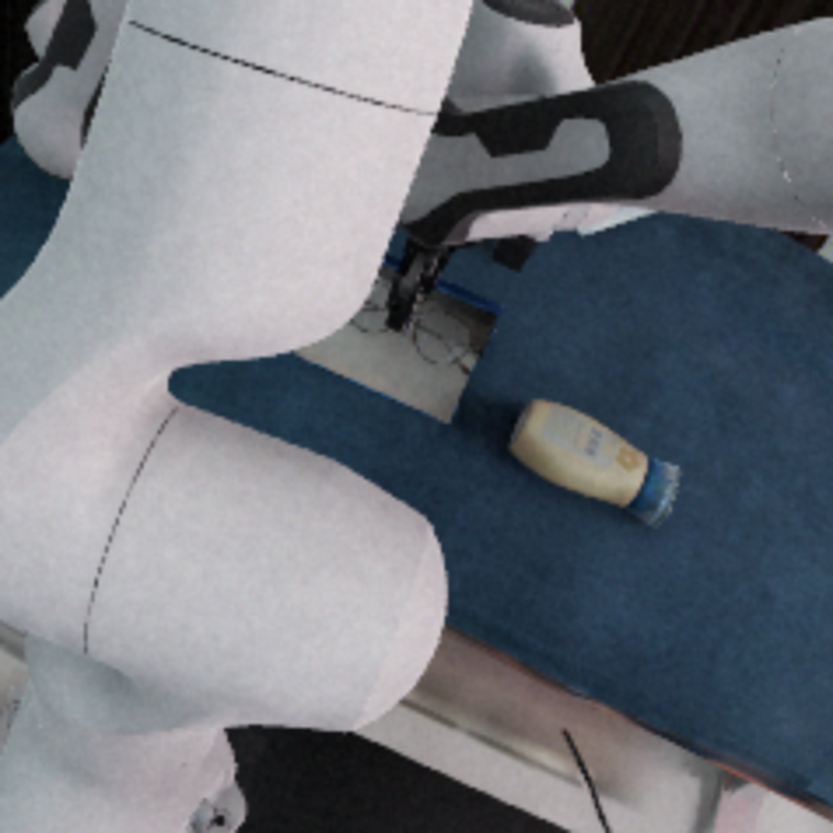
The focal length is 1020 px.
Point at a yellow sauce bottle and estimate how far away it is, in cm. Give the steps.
Location: (554, 432)
Endpoints: (518, 423), (640, 484)
Size in the image = √((640 - 518)² + (484 - 423)²) = 136 px
Real size ≈ 12.2 cm
Distance = focal length × real size / size in the image = 1020 × 12.2 / 136 = 91.5 cm
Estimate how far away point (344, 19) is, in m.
0.264
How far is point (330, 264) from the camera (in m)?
0.311
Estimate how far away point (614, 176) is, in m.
0.483
